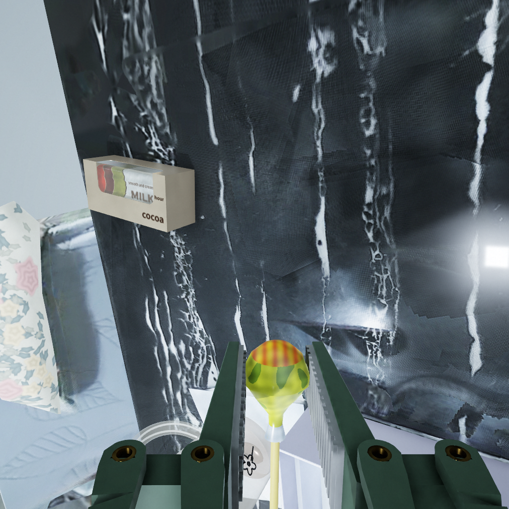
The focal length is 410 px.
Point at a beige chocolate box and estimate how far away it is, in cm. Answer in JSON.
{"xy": [109, 176], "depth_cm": 35.5}
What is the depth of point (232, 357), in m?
0.167
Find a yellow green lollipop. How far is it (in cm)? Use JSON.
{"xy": [277, 390], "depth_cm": 16.1}
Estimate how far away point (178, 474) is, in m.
0.105
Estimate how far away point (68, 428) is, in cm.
64.0
